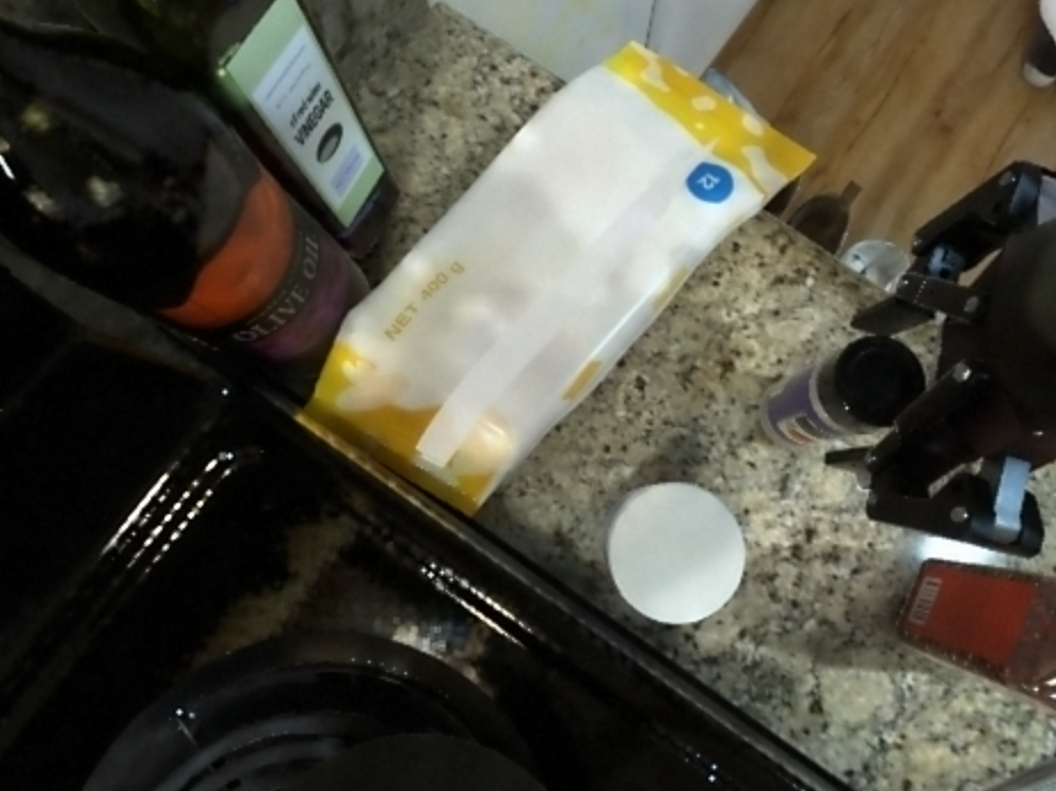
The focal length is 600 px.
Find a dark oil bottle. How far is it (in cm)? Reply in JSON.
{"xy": [236, 250], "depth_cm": 23.5}
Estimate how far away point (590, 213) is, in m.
0.343
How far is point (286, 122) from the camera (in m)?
0.264
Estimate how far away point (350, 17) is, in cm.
36.7
